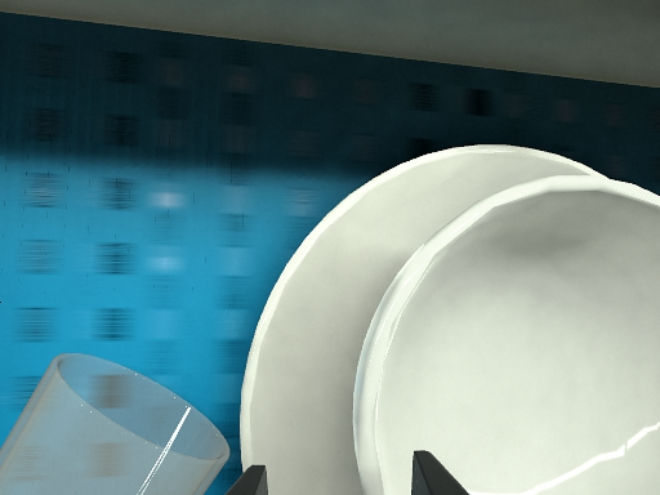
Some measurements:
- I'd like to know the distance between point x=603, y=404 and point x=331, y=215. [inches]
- 4.1 in
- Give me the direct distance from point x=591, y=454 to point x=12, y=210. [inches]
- 7.2 in
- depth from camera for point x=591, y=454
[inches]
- 6.7 in
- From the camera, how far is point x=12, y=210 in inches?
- 6.1 in
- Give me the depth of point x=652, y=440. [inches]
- 6.5 in
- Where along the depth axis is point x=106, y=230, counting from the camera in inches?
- 6.3 in
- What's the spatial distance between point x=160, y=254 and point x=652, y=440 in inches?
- 6.1 in
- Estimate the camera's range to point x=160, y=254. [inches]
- 6.4 in
